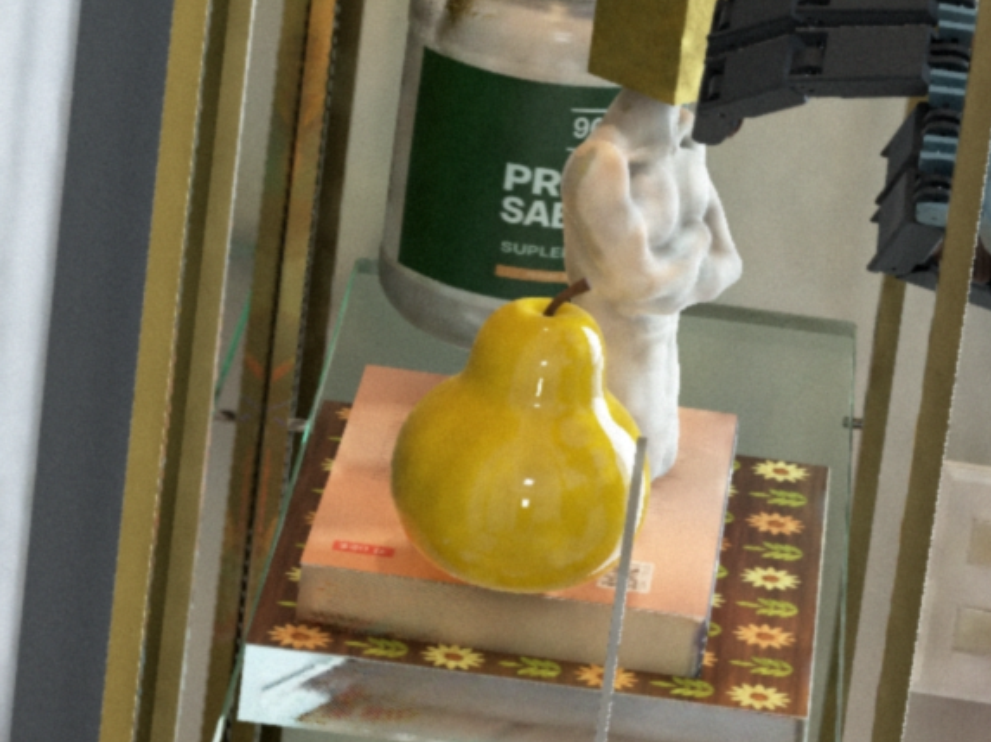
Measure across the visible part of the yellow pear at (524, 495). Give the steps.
Actual size ~ 9.8 cm
Edges: (474, 341), (556, 591)
Apparent size = sqrt((556 - 474)**2 + (591 - 341)**2) = 263 px
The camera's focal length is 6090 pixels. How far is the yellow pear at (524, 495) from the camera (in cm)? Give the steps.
Depth = focal length * actual size / apparent size = 6090 * 9.8 / 263 = 226.9 cm
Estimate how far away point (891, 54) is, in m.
2.144
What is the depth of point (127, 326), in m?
2.085
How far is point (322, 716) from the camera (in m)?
2.262
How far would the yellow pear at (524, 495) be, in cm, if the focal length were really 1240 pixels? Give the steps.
Depth = focal length * actual size / apparent size = 1240 * 9.8 / 263 = 46.2 cm
